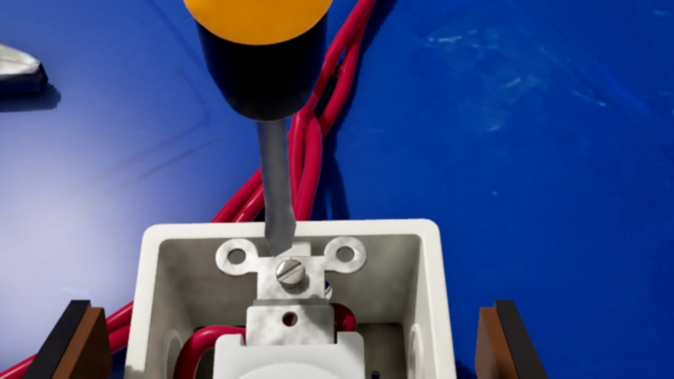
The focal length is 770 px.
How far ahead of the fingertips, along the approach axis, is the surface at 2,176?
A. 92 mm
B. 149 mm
A
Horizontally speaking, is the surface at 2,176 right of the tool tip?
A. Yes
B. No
B
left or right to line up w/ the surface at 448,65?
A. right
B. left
A
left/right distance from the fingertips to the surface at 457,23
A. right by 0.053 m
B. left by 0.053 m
A
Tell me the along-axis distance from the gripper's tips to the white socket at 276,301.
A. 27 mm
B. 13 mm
B
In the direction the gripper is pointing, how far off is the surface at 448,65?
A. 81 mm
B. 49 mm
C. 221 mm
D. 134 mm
D
